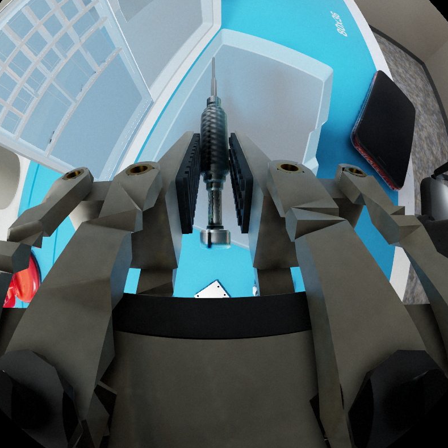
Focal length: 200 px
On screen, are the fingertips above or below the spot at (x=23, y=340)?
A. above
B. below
A.
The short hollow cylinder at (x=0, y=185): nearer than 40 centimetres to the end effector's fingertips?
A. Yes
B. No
A.
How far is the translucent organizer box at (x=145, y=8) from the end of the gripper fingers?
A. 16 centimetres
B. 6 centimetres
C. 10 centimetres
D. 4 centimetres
C.
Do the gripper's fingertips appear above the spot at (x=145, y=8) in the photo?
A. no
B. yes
A.
